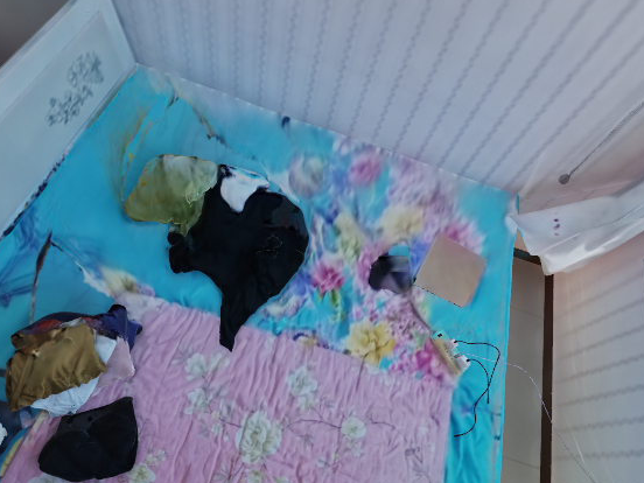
(1) Range to the small white garment located at <247, 182>?
Solution: 2.01m
(2) What's the extra depth of the black gadget located at <384, 272> beyond the olive-brown garment located at <74, 349>?
Solution: 0.52m
(3) Is it the case that the black garment located at <71, 459> lies farther from the camera than the brown cardboard sheet located at <456, 282>? Answer yes or no.
Solution: no
(4) Compute the norm of the vector from the point at <76, 160> to the olive green garment located at <183, 190>.
Solution: 0.49m
(5) Tell me how far into the scene the point at <194, 209> sits, measured from the camera.
Solution: 1.90m
